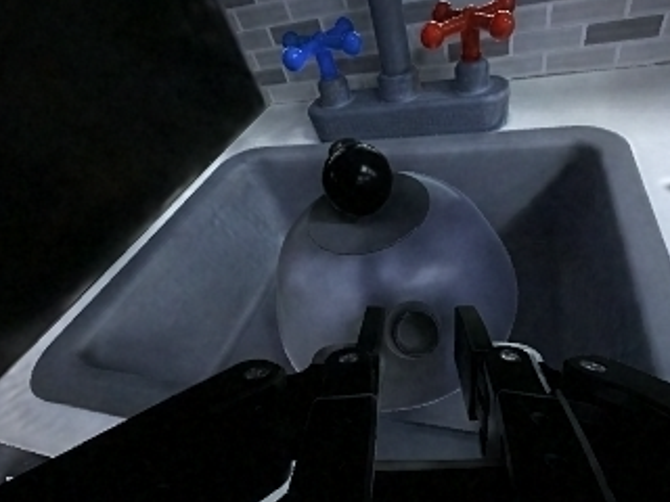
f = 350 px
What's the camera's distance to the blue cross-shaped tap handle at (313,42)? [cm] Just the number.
21.7
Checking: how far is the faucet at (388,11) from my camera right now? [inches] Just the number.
7.4
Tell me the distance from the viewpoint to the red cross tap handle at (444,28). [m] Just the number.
0.177
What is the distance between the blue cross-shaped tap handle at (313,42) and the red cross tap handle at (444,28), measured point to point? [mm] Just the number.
79
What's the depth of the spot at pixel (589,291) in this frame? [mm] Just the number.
144
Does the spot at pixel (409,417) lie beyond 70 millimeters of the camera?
Yes.
